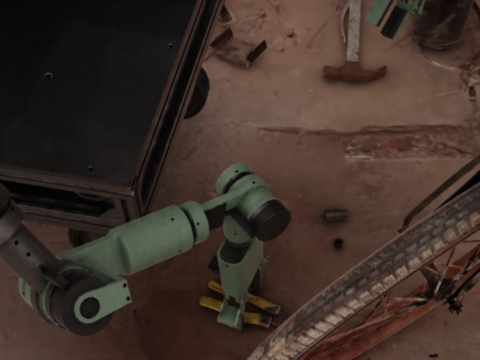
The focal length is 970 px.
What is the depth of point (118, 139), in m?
1.354
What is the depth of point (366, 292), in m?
1.031
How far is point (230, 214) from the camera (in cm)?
129.4
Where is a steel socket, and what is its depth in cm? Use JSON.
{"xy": [332, 214], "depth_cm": 169.7}
